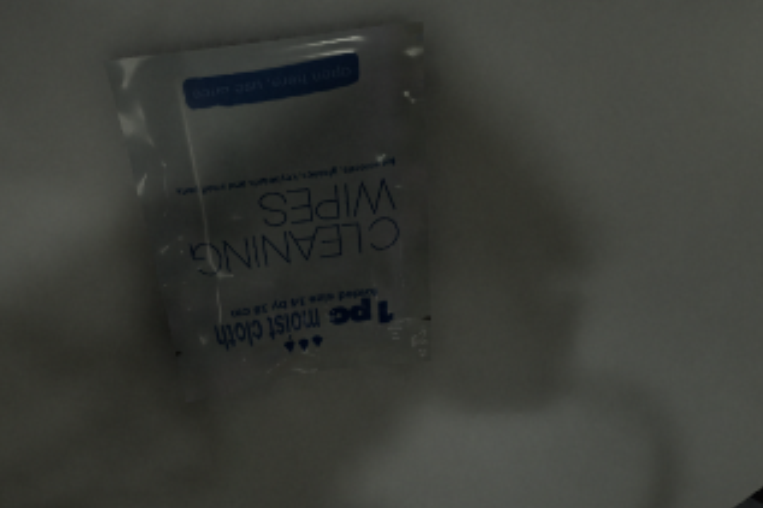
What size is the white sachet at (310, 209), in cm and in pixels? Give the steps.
True size ~ 5.8 cm
Endpoints: (146, 231), (427, 195)
Apparent size = sqrt((427 - 146)**2 + (231 - 195)**2) = 283 px
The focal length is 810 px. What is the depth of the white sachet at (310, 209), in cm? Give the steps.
Depth = focal length * true size / apparent size = 810 * 5.8 / 283 = 16.6 cm
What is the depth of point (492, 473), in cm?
21.7
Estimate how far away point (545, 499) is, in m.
0.223
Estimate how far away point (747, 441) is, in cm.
21.2
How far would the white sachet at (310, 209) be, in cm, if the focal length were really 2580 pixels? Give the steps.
Depth = focal length * true size / apparent size = 2580 * 5.8 / 283 = 52.9 cm
